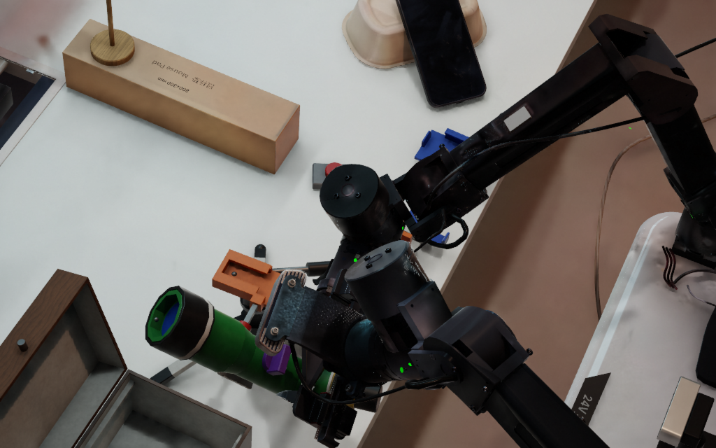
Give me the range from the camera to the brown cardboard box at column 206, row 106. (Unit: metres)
2.00
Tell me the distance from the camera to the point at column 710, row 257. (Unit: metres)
1.97
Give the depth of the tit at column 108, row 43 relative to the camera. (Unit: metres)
2.04
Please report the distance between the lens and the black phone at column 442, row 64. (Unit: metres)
2.11
